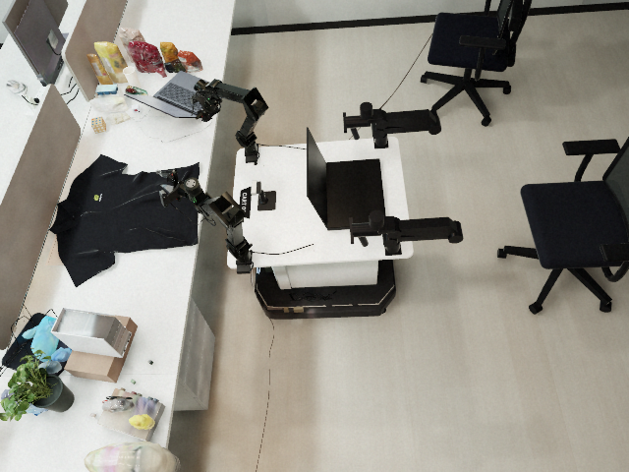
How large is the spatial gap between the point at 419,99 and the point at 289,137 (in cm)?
98.4

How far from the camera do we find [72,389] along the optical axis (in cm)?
197.7

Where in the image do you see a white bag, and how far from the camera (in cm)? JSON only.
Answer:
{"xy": [117, 104], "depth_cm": 277.0}

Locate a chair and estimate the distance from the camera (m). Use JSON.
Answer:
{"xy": [478, 41], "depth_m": 3.022}

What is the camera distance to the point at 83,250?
7.616ft

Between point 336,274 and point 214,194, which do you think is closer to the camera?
point 336,274

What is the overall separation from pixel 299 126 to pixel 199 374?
192.6 cm

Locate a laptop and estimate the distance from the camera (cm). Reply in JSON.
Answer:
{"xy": [339, 198], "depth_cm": 234.9}

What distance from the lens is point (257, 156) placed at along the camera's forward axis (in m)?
2.546

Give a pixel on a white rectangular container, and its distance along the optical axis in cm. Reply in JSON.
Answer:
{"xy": [109, 329], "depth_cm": 183.1}

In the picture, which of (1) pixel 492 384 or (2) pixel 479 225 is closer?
(1) pixel 492 384

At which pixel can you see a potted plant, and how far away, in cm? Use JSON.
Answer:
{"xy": [42, 386], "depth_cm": 183.4}

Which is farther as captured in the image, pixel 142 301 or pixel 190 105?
pixel 190 105

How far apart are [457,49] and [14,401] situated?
299.6 cm

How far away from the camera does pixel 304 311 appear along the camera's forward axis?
278.6cm

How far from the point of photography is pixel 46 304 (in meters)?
2.188

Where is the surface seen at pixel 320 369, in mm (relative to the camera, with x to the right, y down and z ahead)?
(33, 697, 2723)

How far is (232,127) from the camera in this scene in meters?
3.743

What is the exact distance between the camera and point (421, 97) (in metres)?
3.775

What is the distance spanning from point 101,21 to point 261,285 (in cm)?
177.1

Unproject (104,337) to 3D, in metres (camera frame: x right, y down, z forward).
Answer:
(-0.732, 0.355, 1.815)

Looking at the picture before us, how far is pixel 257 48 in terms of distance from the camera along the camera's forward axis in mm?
4214
